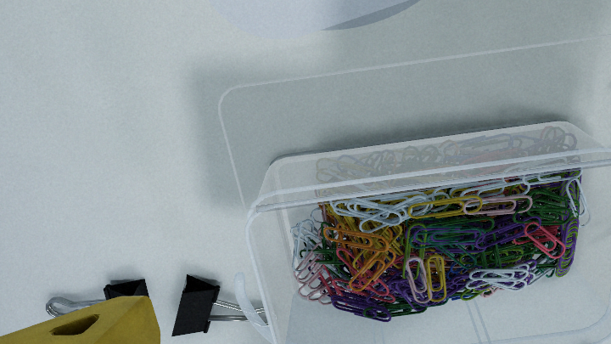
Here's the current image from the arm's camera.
- Which way, and how far, should the hand shift sideways to be centered on the spot at (43, 308)? Report lengths in inches. Answer in a sentence.
- The lateral move that lines the hand up with the spot at (43, 308) is 6.3 inches left.
- How far is the clear plastic box at (372, 129) from the fingertips, broken down into sideways, up-down and forward-back? Report lengths in inches. Answer in a sentence.
- Relative to the jaws and in their own frame, the clear plastic box at (372, 129) is 0.1 inches left, 0.1 inches up and 2.7 inches forward.
- Before approaching the spot at (105, 73), how far must I move horizontally and vertically to be lined up? Report lengths in inches. Answer in a sentence.
- In its own frame, the gripper should go toward the spot at (105, 73) by 4.1 inches left and 0.3 inches up.
- In the direction the gripper is pointing, how far off is the spot at (105, 73)? Report lengths in inches. Answer in a sentence.
- Moving straight along its axis, the tool tip reaches the level of the spot at (105, 73) after 4.3 inches.
